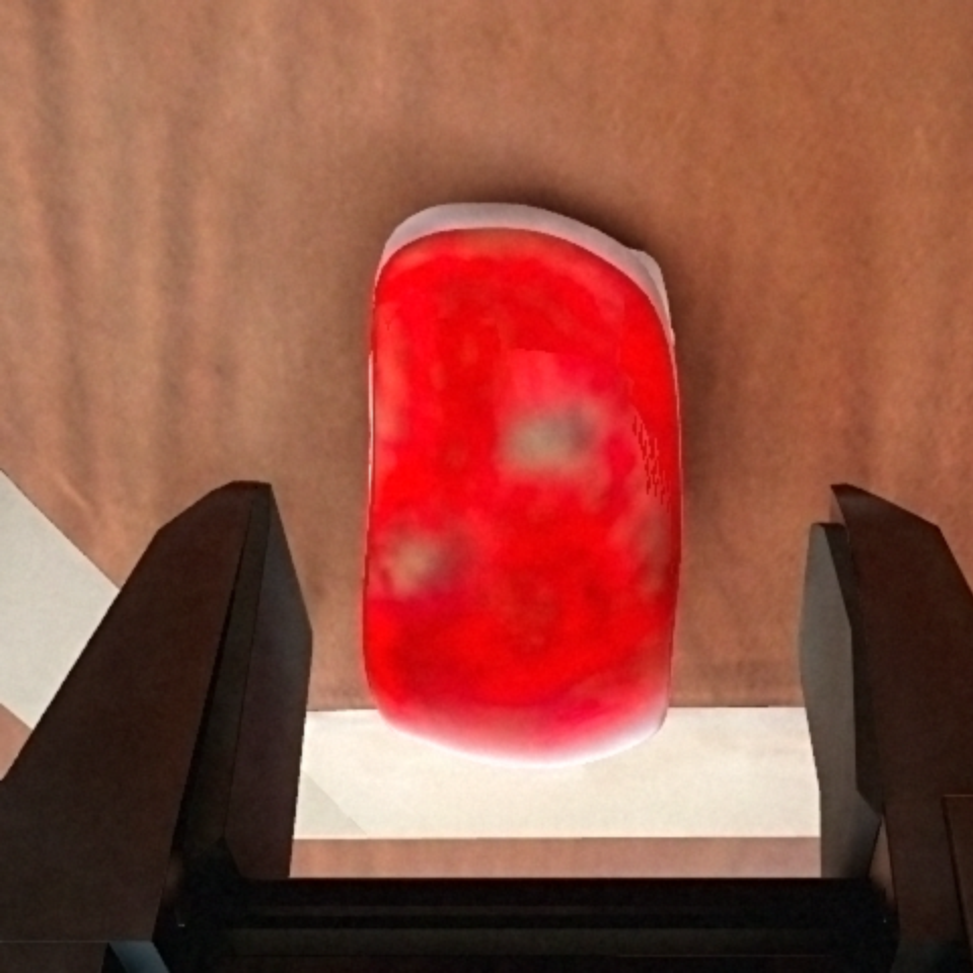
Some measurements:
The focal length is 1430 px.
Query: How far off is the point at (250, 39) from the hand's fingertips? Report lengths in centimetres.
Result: ~5.6 cm
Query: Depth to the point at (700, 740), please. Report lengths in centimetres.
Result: ~19.0 cm
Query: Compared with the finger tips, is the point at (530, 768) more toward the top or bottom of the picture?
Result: bottom
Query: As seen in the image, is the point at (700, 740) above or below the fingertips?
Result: below
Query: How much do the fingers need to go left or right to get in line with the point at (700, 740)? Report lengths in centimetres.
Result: 1.6 cm to the right
